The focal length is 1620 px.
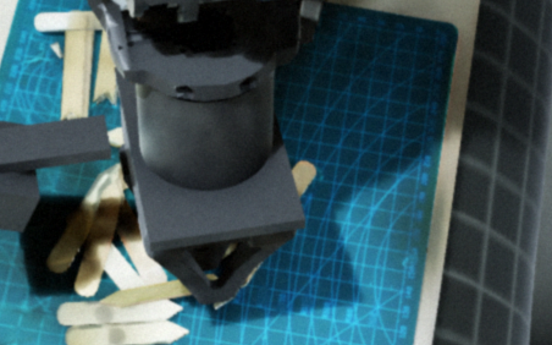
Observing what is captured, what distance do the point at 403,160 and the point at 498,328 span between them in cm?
9.9

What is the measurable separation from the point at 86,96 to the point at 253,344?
15.5 cm

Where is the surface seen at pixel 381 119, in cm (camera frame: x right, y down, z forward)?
(5.4, -2.7, 82.4)

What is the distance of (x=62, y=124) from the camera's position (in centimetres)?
68.2

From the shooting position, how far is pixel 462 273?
0.811m

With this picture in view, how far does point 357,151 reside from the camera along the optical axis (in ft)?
2.675

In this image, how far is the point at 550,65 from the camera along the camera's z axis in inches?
36.23

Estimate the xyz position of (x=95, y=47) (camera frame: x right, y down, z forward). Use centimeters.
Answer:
(-9.2, -6.4, 83.3)

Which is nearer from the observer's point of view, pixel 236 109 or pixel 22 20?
pixel 236 109

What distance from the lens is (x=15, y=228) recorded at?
0.681 metres

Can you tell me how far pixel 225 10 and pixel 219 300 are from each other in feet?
0.541

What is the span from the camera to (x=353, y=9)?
850mm

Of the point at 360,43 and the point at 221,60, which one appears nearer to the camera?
the point at 221,60

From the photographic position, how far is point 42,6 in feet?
2.760

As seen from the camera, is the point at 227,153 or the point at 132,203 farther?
the point at 132,203

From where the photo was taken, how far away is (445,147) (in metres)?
0.821

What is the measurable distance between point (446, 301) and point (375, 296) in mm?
40
